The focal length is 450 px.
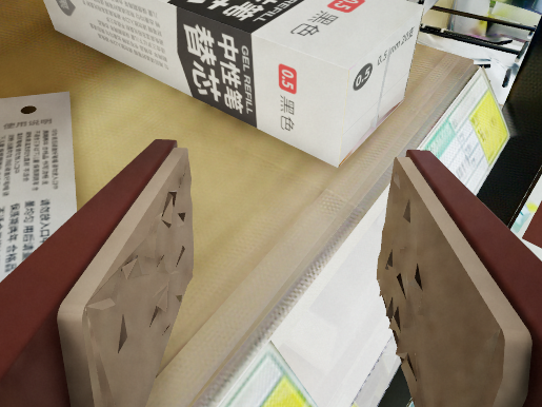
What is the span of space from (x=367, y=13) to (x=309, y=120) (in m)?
0.04

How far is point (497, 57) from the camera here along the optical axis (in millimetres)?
969

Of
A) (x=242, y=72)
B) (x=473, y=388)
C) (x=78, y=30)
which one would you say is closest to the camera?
(x=473, y=388)

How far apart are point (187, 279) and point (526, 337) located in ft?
0.16

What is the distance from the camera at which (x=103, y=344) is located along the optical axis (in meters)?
0.04

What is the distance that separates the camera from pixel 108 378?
40 mm

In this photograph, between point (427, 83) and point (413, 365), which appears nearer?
point (413, 365)

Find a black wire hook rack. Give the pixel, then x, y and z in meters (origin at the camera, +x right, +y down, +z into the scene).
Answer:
[468,40], at (0.258, -0.212, 0.581)

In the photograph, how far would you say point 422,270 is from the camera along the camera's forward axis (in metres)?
0.05

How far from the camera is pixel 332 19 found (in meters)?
0.16

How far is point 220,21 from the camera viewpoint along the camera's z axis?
16.4 centimetres

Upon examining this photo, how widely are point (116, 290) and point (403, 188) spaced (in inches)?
1.54

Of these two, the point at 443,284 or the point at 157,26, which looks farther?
the point at 157,26

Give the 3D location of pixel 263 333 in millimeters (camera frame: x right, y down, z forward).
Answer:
(-2, 37, 130)

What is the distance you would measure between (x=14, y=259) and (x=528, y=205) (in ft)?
3.53

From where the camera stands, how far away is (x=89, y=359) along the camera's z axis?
0.119 feet

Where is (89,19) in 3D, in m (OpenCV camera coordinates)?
(-0.092, -0.093, 0.222)

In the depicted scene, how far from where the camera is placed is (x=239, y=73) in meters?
0.17
